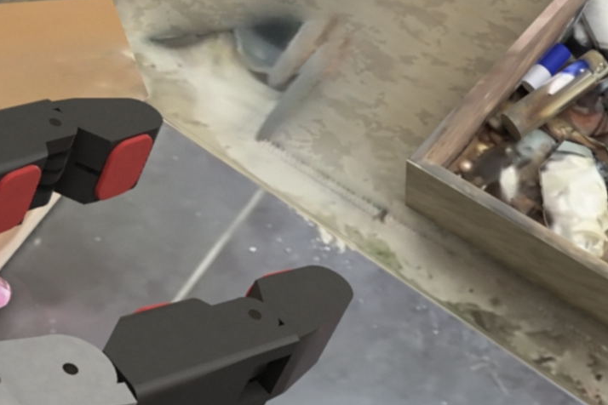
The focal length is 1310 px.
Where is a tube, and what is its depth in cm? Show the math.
Position in the image: (552, 93)
Endpoints: (507, 129), (605, 59)
Apparent size = √((605 − 507)² + (129 − 59)²) = 120 px
Physical size ≈ 9.3 cm
Distance = focal length × physical size ÷ apparent size = 1310 × 9.3 ÷ 120 = 101.5 cm
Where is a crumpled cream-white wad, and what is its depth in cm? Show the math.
Position in the image: (583, 188)
Endpoints: (542, 204), (607, 196)
Apparent size = √((607 − 542)² + (204 − 196)²) = 65 px
Physical size ≈ 4.7 cm
Distance = focal length × physical size ÷ apparent size = 1310 × 4.7 ÷ 65 = 94.7 cm
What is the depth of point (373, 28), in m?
1.11
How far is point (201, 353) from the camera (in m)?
0.49
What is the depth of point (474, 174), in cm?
102.4
